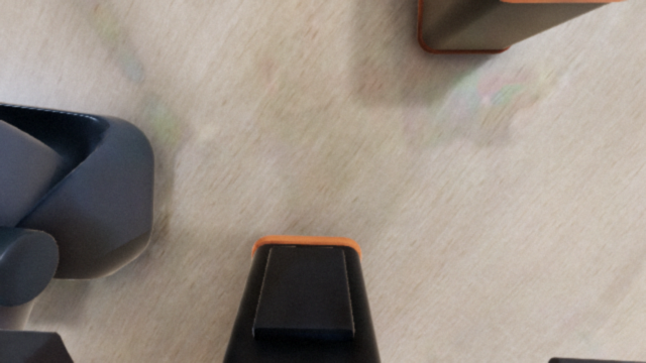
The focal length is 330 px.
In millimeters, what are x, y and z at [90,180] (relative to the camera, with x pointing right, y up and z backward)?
(-103, 0, -147)

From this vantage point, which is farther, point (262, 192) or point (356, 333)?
point (262, 192)

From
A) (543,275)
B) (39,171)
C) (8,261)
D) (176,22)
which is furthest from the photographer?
(543,275)

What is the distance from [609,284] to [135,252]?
0.295 m

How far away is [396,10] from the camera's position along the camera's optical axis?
0.189 meters

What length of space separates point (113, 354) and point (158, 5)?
9.17 inches

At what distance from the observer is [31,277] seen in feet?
0.360

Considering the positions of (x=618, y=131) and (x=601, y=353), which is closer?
(x=618, y=131)

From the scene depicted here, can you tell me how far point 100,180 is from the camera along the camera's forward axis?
15.3cm

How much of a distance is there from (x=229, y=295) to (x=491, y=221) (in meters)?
0.177

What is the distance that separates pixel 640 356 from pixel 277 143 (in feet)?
0.917

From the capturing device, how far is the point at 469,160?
203 millimetres

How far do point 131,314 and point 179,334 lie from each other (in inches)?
1.37

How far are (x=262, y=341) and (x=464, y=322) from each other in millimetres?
161

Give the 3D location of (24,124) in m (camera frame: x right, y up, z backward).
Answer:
(-0.168, 0.032, -0.187)

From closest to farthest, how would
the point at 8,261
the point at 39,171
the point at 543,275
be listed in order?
the point at 8,261 → the point at 39,171 → the point at 543,275

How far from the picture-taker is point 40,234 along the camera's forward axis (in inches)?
4.38

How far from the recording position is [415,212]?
21.0 centimetres

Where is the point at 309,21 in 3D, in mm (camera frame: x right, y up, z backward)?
(-8, 92, -192)

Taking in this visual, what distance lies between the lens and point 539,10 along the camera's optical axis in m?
0.120

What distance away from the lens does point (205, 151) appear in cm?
20.6

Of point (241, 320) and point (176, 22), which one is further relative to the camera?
point (176, 22)

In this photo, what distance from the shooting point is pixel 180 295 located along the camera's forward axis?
224 millimetres
